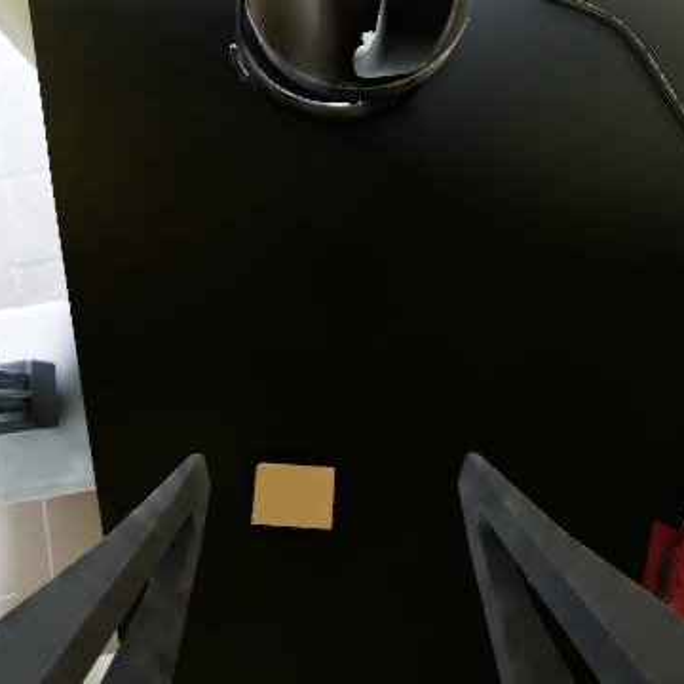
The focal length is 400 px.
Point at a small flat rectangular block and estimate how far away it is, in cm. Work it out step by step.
Position in the image: (312, 494)
Edges: (254, 493), (332, 498)
Apparent size = sqrt((332 - 254)^2 + (498 - 493)^2) = 78 px
Real size: about 4.7 cm
Depth = focal length * real size / apparent size = 400 * 4.7 / 78 = 24.1 cm
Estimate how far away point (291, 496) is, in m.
0.243
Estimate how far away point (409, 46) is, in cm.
17.5
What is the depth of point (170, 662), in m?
0.091
